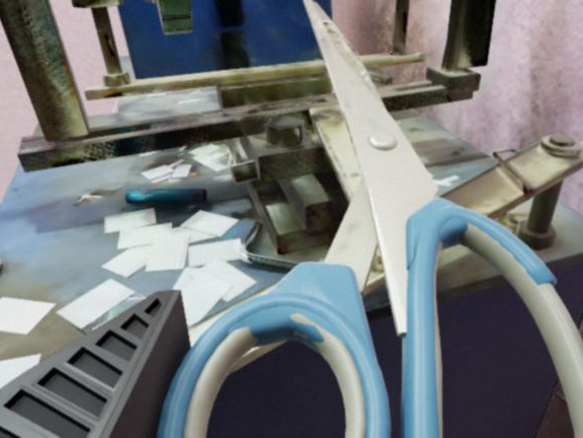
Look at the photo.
* **the white scraps near 215,165 horizontal side vs hand:** left
* **the dark bent rod L/R of the fingertips:** left
* **Wrist camera up/down from the gripper's centerline toward the surface at 343,49:** up
* **in-hand camera vertical offset from the tool axis to the surface at 411,179:** up 0.018 m
* **vertical aim offset for the surface at 394,51, gripper frame:** up 0.014 m
* **the surface at 394,51 lateral displacement relative to the gripper:** right 0.040 m
* **the surface at 343,49 offset left or right of the fingertips:** left 0.006 m
* **side offset from the fingertips to the surface at 411,179:** right 0.010 m
